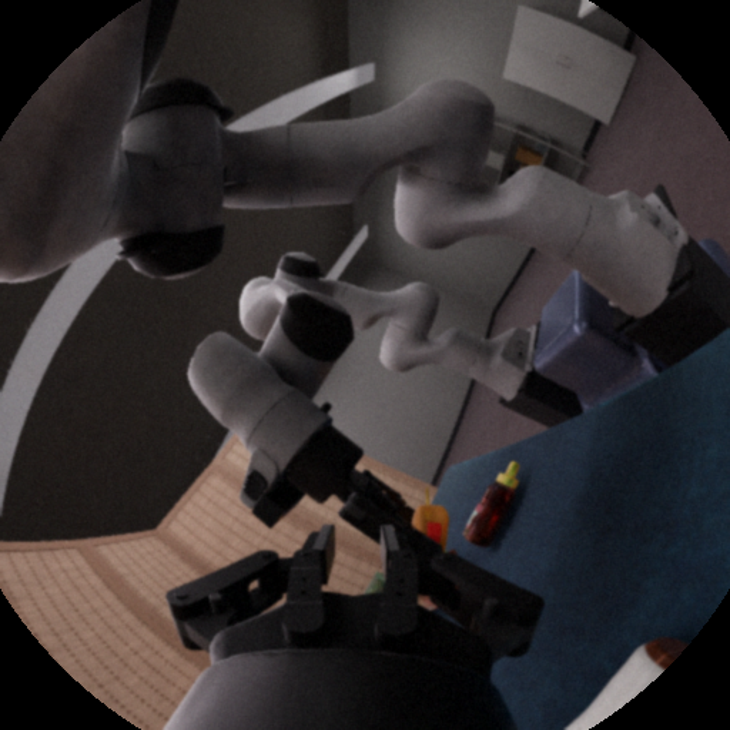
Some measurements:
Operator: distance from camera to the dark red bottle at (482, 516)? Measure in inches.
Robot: About 17.1 in from the camera.
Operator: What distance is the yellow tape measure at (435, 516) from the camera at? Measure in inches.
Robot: Around 10.5 in.
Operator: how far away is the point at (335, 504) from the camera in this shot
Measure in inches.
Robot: Roughly 50.6 in from the viewpoint.
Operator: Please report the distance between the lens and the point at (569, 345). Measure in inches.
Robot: Looks like 18.2 in.
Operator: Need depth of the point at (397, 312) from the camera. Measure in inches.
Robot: I'd say 29.0 in.
